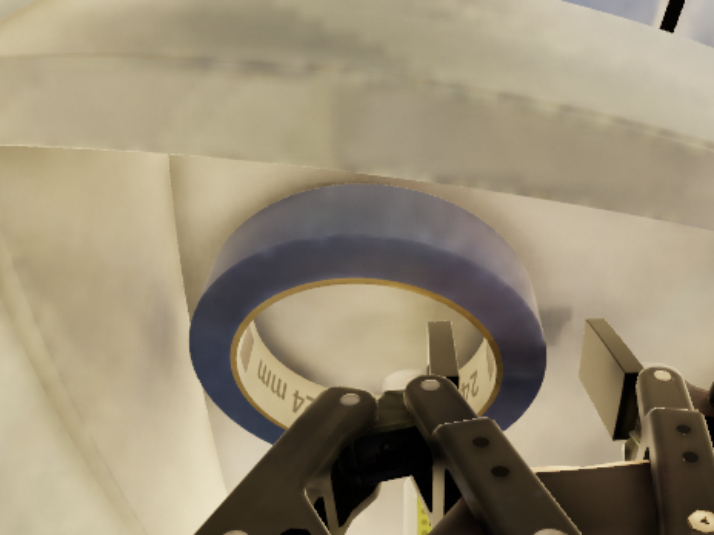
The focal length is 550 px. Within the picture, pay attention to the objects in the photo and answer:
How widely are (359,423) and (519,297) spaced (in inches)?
2.08

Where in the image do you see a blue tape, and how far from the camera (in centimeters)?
(353,220), 13.1 centimeters

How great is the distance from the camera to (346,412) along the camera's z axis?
0.380ft

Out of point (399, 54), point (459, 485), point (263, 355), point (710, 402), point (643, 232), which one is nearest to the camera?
point (399, 54)

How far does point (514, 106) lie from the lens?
2.26 inches

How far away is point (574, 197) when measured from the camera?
64mm

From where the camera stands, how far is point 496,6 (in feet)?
0.302

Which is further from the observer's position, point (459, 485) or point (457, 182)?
point (459, 485)

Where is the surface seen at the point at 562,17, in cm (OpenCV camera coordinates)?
(3.9, -5.0, 9.5)

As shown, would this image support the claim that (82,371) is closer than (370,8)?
No

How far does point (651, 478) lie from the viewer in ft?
0.287

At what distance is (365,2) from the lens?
0.082 m

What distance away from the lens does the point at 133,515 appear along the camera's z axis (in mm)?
140

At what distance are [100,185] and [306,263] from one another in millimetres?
52

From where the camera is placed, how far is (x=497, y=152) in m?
0.061

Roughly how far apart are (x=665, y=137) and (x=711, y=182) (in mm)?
10

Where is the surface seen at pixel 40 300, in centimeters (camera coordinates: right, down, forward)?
(-5.7, 0.5, 8.9)

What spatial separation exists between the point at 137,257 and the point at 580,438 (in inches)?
7.75
